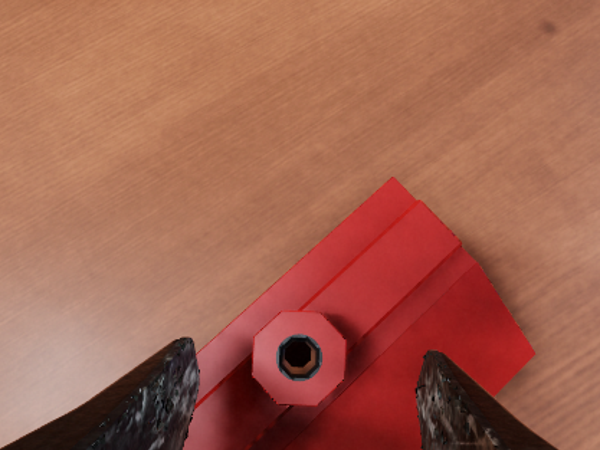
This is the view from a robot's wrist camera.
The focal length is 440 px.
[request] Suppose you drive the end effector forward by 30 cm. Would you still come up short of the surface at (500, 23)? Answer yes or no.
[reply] No.
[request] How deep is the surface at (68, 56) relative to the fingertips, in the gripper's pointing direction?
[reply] That'd be 12.3 cm.
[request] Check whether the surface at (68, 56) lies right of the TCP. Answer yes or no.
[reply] No.
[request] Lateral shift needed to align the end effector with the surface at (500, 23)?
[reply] Best guess: 7.3 cm right.
